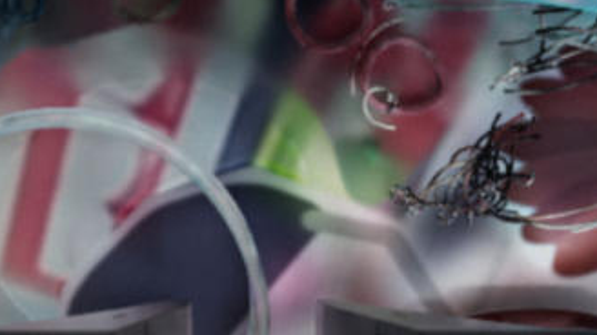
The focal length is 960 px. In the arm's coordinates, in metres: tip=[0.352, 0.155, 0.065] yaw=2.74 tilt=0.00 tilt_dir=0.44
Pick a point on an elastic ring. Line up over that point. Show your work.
Elastic ring: pixel (119, 10)
Spot straight below the gripper: (252, 309)
Gap right in the picture ≈ -0.028 m
Gap up in the picture ≈ 0.063 m
Picture right, in the arm's axes = (cos(yaw), sin(yaw)) = (cos(2.74), sin(2.74)) = (-0.920, 0.391)
Picture up, in the arm's axes = (-sin(yaw), cos(yaw)) = (-0.391, -0.920)
Move = gap right * picture right + gap up * picture up = -0.028 * (-0.920, 0.391) + 0.063 * (-0.391, -0.920) = (0.001, -0.069) m
Target = tip + move = (0.352, 0.155) + (0.001, -0.069) = (0.353, 0.086) m
Length of the move = sqrt(0.001^2 + (-0.069)^2) = 0.069 m
Lined up already (within 0.02 m)? 0.069 >= 0.02, so no
